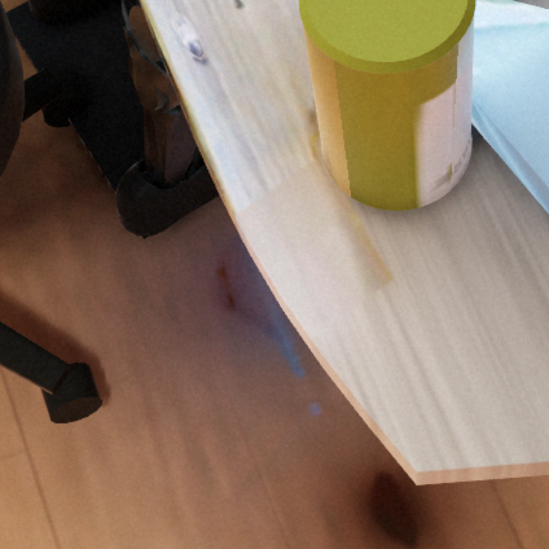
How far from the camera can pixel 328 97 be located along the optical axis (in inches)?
22.97

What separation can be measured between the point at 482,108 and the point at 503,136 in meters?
0.02

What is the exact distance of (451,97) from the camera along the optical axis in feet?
1.90

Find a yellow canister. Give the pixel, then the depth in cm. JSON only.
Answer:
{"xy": [360, 61], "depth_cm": 54.4}

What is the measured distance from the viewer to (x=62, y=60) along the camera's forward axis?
5.131 ft

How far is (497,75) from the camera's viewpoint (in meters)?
0.65

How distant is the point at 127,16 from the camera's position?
4.231ft

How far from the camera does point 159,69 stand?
1270 mm

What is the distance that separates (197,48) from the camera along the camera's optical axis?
0.69 metres

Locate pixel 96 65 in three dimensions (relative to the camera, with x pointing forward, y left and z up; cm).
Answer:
(155.7, 18.2, 21.4)

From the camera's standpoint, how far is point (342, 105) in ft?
1.90

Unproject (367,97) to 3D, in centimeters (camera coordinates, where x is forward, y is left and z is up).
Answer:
(56.3, -3.5, 6.6)
